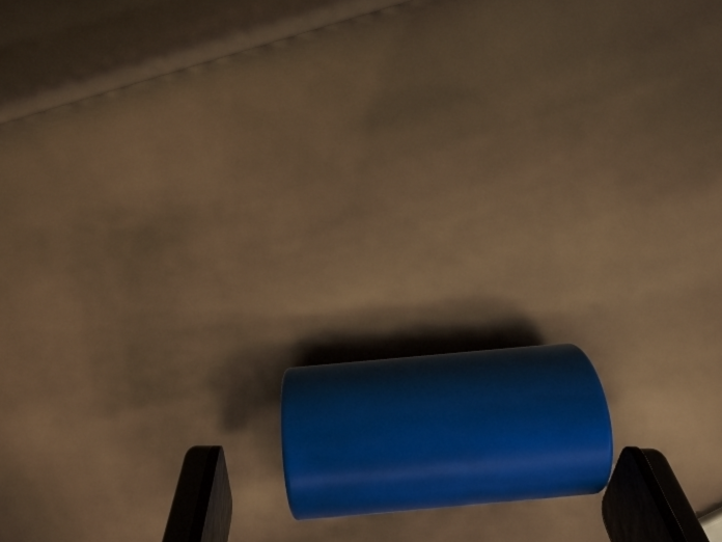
I wonder if the blue cylinder block seen at (518, 414) is further away from the camera than the spot at (272, 376). (yes/no)

No.

Tell me how far into the scene the spot at (325, 278) sits, measured from the camera.

About 124 mm from the camera.

Depth estimate for the spot at (696, 196), please.

Roughly 123 mm from the viewpoint.

From this vantage point, how far off is the spot at (286, 139)?

About 115 mm from the camera.

